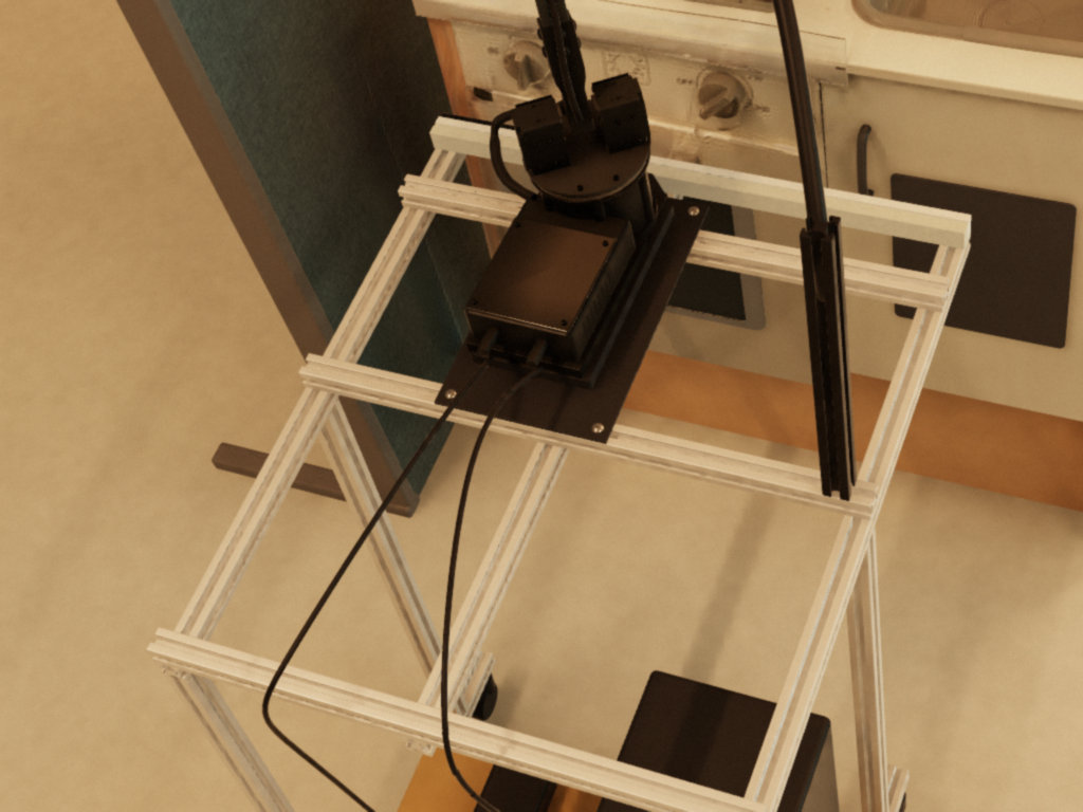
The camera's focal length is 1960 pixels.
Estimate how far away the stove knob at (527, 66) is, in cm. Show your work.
Physical span ≈ 4.4 cm
Opposite edges: (512, 43), (539, 83)
Apparent span = √((539 - 512)² + (83 - 43)²) = 48 px
Distance = focal length · physical span / apparent span = 1960 · 4.4 / 48 = 179.7 cm
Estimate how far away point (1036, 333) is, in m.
1.794
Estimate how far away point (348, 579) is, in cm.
220.0
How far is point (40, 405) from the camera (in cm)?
242.4
